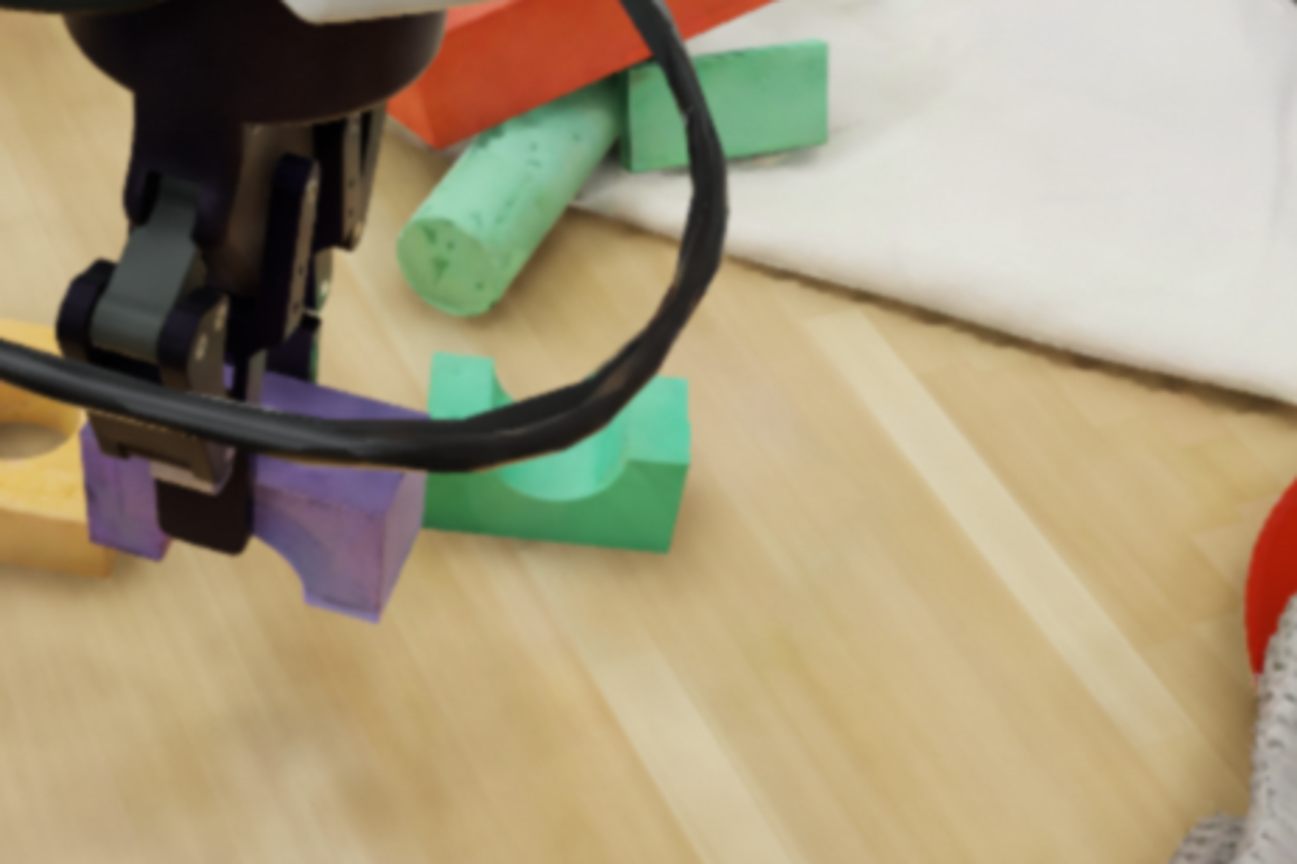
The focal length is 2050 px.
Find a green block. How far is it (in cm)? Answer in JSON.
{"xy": [465, 216], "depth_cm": 62.9}
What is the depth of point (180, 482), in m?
0.449
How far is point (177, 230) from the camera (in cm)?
38.9
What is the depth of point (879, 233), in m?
0.683
